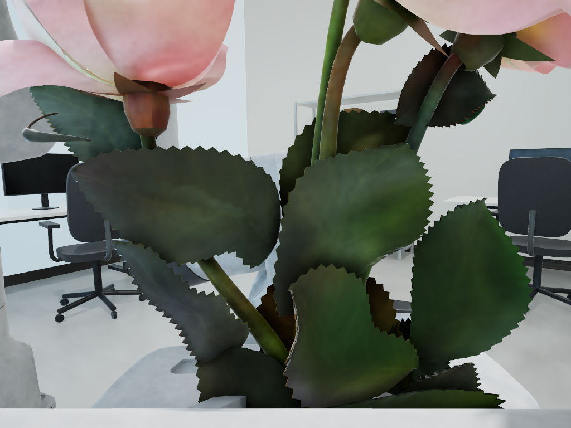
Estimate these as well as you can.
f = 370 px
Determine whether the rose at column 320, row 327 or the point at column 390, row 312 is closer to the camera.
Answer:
The rose at column 320, row 327.
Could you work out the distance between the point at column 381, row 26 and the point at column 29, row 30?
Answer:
8.7 centimetres.
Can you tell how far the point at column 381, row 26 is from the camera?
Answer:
8.0 centimetres.
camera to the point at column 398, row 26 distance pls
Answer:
8.0 centimetres.
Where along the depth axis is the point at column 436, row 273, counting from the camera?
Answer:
10.2 centimetres.
